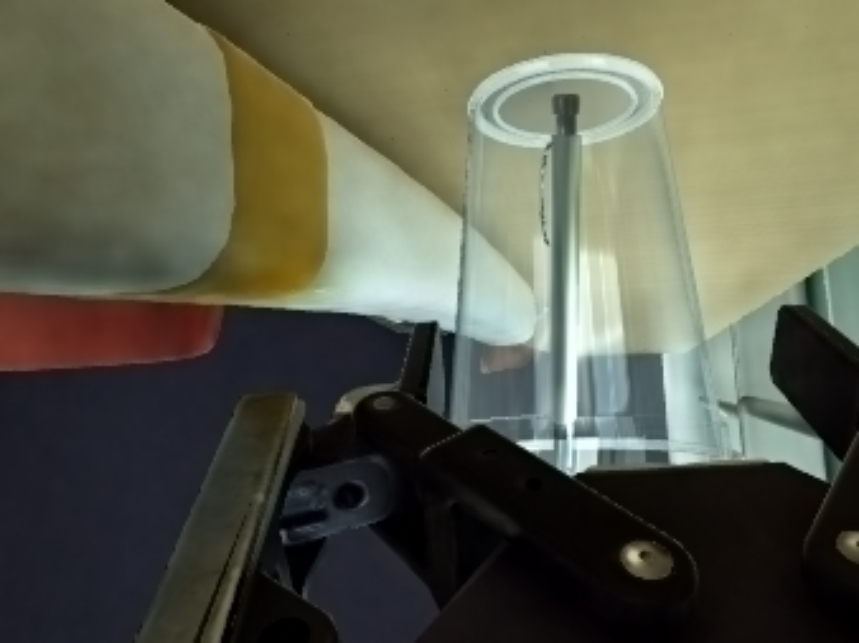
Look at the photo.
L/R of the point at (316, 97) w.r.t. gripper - left
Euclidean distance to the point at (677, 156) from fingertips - 125 mm
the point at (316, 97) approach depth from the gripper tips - 54 mm
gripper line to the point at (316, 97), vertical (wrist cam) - up: 57 mm
